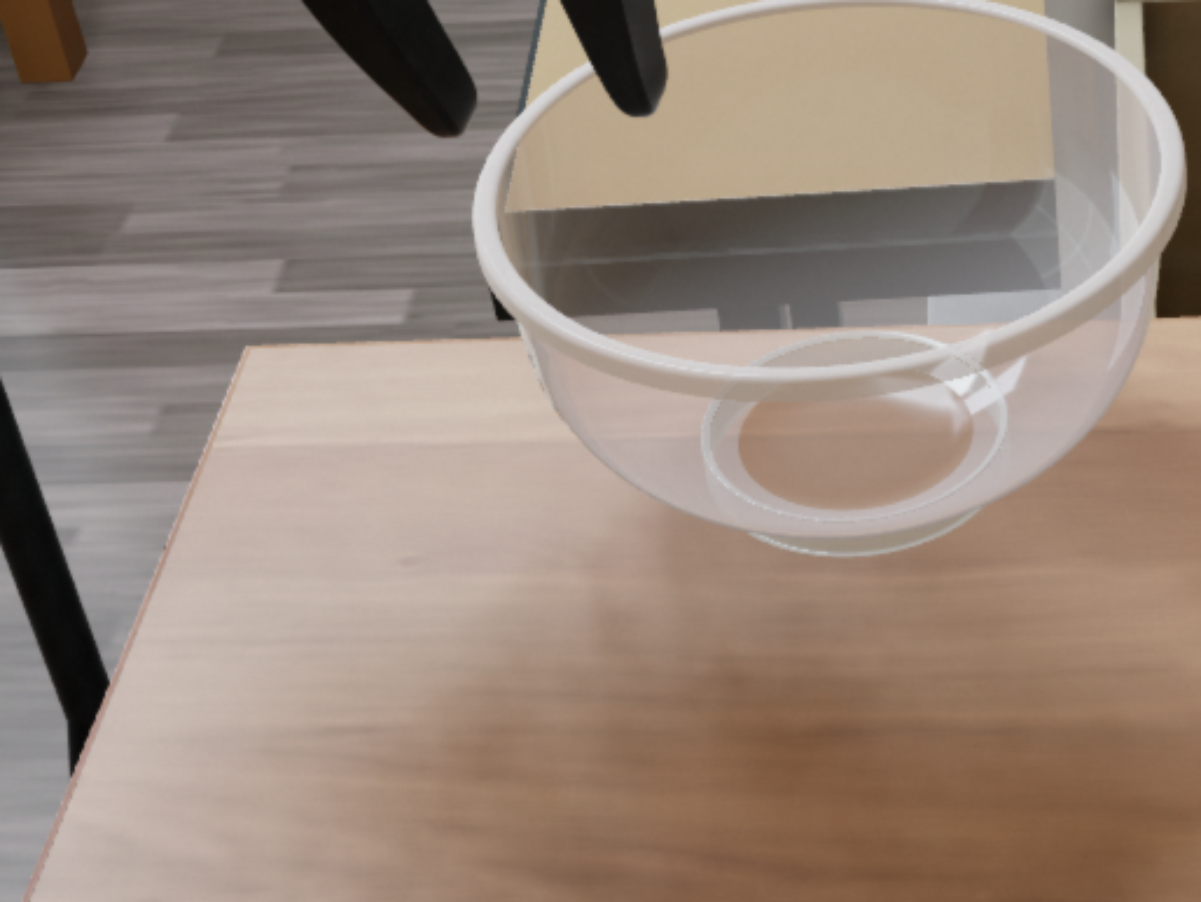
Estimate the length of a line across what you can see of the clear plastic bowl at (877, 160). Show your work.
Physical span ≈ 15.6 cm
Edges: (551, 405), (1163, 99)
Span in the image = sqrt((1163 - 551)^2 + (405 - 99)^2) = 684 px
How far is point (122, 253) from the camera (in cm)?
240.2
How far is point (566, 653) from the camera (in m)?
0.601
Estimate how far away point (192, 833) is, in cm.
56.6
